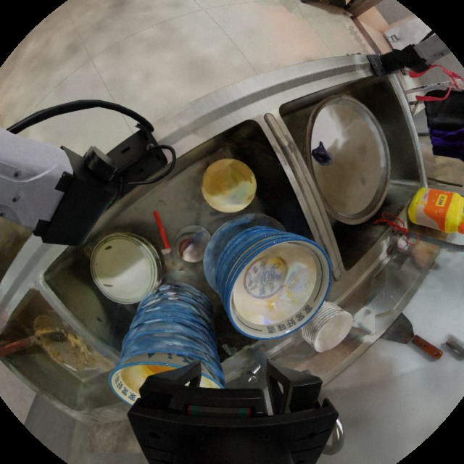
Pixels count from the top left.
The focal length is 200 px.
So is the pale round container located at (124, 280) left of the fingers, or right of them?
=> Left
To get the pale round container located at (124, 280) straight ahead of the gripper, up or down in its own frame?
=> Up
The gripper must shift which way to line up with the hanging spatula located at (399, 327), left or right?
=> Right
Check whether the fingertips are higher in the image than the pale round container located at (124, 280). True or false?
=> False
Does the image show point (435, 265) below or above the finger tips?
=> Above
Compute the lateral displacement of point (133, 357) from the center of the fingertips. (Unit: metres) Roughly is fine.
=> 0.15 m to the left
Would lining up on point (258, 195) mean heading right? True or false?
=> True
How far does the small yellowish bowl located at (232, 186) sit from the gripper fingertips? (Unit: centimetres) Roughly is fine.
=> Around 36 cm
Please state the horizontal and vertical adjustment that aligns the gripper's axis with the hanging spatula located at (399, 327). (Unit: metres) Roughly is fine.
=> 0.40 m to the right and 0.09 m down
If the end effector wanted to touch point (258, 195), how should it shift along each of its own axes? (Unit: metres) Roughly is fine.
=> 0.07 m to the right, 0.26 m up and 0.34 m forward
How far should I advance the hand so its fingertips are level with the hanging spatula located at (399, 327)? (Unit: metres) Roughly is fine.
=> Around 0.17 m
